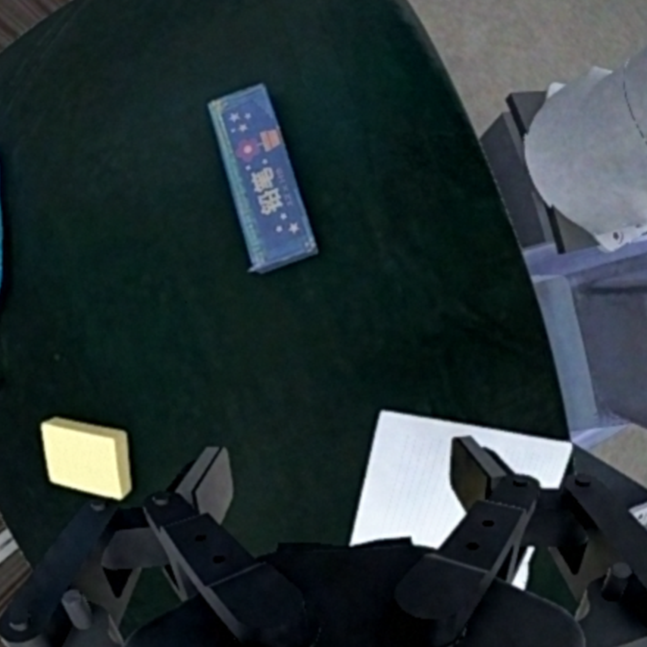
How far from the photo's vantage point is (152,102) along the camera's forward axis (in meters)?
0.336

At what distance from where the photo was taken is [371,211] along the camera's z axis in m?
0.336

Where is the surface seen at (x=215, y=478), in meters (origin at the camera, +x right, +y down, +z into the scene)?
(-0.037, 0.052, 0.122)

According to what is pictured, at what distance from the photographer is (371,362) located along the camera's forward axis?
342 mm

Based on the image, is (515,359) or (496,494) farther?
(515,359)

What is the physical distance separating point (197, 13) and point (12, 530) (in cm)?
69.1

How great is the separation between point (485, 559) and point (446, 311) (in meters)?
0.295

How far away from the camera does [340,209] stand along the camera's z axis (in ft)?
1.104

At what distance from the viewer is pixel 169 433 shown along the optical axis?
0.350m

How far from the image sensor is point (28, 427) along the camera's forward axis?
0.357 metres

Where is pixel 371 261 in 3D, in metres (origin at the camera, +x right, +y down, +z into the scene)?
(0.041, -0.055, 0.338)

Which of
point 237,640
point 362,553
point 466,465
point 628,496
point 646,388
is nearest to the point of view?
point 237,640

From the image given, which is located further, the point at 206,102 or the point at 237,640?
the point at 206,102

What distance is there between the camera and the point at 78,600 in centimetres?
5.2

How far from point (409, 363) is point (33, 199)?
1.458 ft

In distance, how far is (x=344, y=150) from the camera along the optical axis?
0.334 meters
